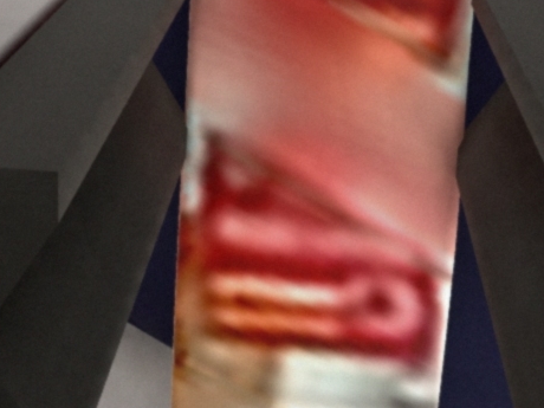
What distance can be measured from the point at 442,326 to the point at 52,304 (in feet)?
0.198

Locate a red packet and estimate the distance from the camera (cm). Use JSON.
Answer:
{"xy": [295, 259], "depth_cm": 13.4}

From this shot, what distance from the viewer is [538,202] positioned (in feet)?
0.337

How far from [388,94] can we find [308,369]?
2.9 cm

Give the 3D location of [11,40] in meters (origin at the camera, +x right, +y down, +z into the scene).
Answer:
(-0.017, -0.011, 0.089)

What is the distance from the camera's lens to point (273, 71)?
5.26 inches

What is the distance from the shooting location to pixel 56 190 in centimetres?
6.8

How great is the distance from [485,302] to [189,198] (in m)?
0.063

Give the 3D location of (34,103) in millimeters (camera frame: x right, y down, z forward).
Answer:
(-14, -6, 79)

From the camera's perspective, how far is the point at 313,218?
0.439 ft

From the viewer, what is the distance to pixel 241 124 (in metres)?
0.134

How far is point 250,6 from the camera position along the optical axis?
0.439ft

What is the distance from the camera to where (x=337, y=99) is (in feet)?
0.438

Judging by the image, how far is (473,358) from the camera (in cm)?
18.4
